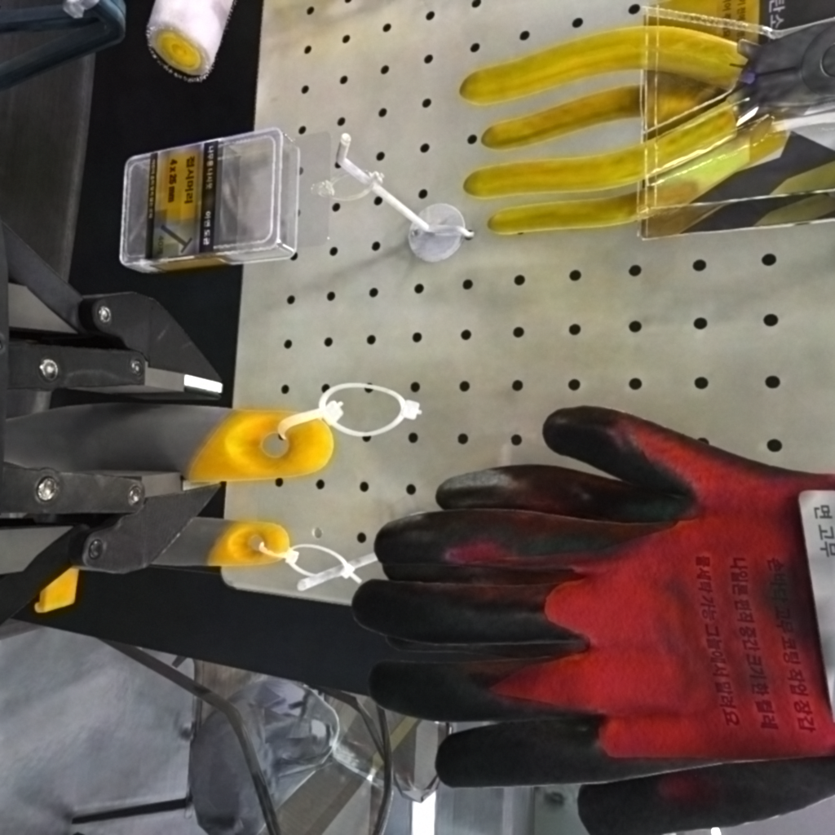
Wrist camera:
how far is the clear pack at (253, 203) away from the gripper tips
Approximately 0.135 m.
What does the arm have to do, in the gripper's frame, to bring its fingertips to the blue grey basket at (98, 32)?
To get to the blue grey basket: 0.098 m to the left, 0.209 m up and 0.080 m forward.
how far forward must the claw go to be level with the paint roller
About 0.145 m.
